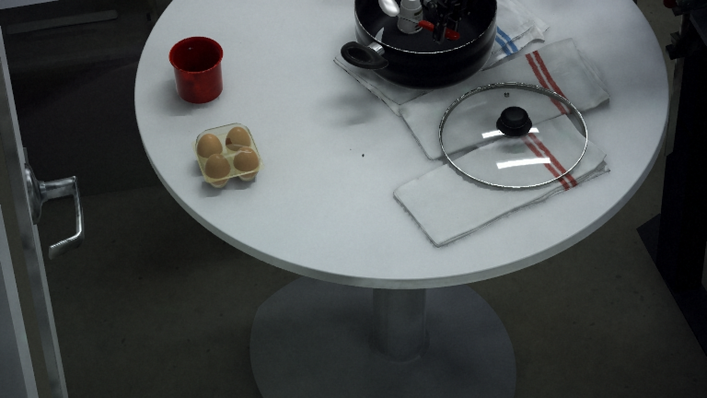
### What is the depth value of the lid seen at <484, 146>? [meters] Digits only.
3.73

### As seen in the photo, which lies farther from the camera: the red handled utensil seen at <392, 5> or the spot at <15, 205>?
red handled utensil seen at <392, 5>

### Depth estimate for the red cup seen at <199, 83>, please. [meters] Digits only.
3.82

